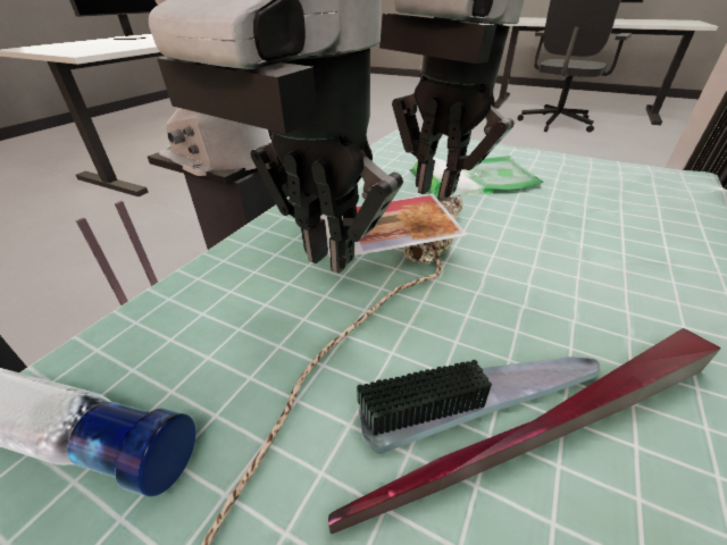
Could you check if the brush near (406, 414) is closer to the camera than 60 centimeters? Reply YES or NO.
YES.
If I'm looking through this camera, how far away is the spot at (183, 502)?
23.4 centimeters.
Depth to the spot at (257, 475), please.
24.7 centimeters.
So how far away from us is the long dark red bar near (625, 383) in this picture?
27.2 centimeters.
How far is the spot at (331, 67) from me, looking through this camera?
21.2 centimeters.
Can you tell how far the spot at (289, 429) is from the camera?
27.2 centimeters.
